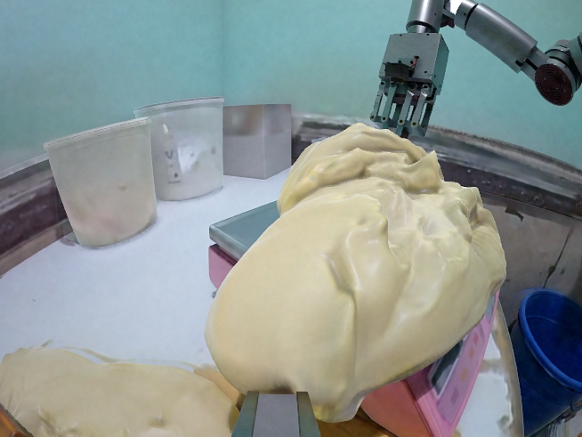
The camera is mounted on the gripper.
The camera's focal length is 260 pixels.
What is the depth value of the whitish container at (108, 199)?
It's about 41.7 centimeters away.
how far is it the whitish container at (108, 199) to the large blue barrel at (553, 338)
Close to 163.2 centimeters.
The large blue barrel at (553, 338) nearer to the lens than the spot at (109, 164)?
no
